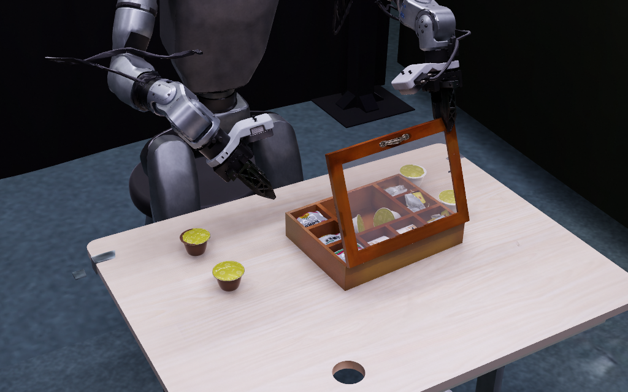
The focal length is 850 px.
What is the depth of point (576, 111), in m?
2.56
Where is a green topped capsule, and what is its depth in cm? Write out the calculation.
Position in the image: (232, 279)
Opposite edges: (228, 260), (228, 291)
Size in pixels = 291 - 260 = 31 px
True size ~ 5.2 cm
Distance = focal length * true size / size in pixels = 850 * 5.2 / 31 = 142.6 cm
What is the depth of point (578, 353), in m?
2.19
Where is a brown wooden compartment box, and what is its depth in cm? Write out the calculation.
Position in the image: (412, 176)
Opposite edges: (288, 237), (463, 181)
Size in pixels = sqrt((463 - 288)**2 + (237 - 181)**2) = 184 px
True size ~ 32.5 cm
Distance = focal length * true size / size in pixels = 850 * 32.5 / 184 = 150.1 cm
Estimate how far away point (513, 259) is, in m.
1.49
